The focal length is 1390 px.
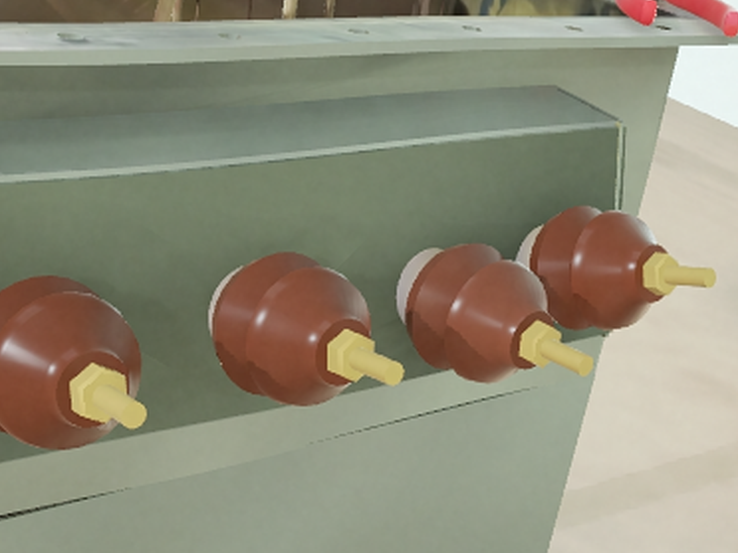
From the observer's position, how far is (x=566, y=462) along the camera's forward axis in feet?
3.341

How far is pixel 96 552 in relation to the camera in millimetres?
767

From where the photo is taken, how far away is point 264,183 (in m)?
0.646

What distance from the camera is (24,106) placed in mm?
623

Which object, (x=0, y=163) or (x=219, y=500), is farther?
(x=219, y=500)

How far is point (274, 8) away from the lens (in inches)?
39.69

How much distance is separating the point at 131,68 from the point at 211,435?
0.231 meters

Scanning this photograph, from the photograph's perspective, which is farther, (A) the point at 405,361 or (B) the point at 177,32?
(A) the point at 405,361

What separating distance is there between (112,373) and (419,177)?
0.786ft

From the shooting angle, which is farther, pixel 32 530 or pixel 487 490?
pixel 487 490

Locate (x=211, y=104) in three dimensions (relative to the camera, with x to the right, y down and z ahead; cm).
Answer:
(-7.8, -8.5, 68.6)

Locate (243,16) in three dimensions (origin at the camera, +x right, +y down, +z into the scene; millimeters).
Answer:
(-90, -186, 994)

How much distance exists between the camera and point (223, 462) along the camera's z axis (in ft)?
2.616

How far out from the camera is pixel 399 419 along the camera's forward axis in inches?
34.73

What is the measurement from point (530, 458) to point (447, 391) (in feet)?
0.400

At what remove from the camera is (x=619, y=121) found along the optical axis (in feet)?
2.601

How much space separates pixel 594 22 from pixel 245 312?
32.2 cm
